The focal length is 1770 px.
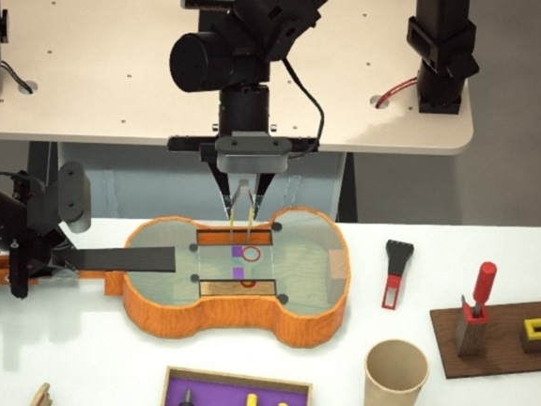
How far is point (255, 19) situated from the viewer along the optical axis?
6.310 ft

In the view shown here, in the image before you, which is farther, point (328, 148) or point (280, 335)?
point (328, 148)

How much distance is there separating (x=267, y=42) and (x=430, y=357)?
41.2 centimetres

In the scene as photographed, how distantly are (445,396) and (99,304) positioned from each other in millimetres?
412

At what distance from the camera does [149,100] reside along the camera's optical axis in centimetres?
227.7

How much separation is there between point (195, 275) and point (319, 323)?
151 millimetres

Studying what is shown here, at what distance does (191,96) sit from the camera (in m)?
2.287

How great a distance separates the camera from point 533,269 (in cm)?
212.6

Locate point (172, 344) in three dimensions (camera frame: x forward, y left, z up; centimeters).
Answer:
(201.6, 11.2, -16.2)

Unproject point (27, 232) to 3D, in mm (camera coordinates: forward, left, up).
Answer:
(1922, 265, -32)

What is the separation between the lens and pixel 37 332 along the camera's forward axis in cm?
201.3

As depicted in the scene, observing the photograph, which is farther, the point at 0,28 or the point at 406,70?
the point at 406,70

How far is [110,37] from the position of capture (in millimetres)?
2344

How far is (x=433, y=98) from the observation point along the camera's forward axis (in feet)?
7.466

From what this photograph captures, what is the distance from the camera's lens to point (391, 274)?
6.738 ft

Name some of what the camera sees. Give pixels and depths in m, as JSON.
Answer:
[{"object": "black flared handle", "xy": [397, 259], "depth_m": 2.083}, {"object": "brown paper cup", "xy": [402, 378], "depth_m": 1.967}, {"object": "violin", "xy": [306, 299], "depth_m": 1.996}, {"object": "wooden tool stand", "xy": [537, 335], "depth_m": 2.014}]

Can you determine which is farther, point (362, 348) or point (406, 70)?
point (406, 70)

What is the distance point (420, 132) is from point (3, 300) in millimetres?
592
